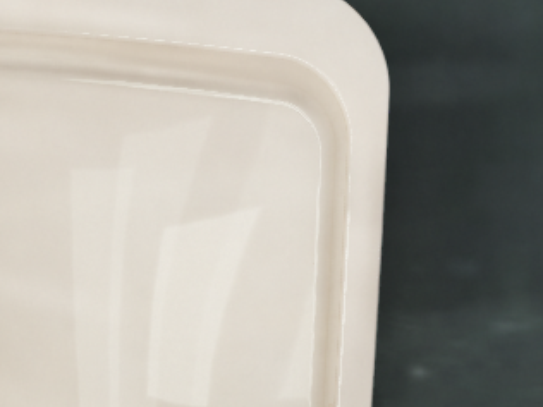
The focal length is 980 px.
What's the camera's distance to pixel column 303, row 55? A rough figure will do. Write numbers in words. Seventeen centimetres.
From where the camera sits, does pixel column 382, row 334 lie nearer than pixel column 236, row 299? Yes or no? No.
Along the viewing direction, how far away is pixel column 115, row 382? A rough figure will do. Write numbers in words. Twenty centimetres.
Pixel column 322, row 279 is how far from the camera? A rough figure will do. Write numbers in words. Eighteen centimetres.
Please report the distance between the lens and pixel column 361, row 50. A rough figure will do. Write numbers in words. Seventeen centimetres.
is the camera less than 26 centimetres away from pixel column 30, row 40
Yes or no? Yes.
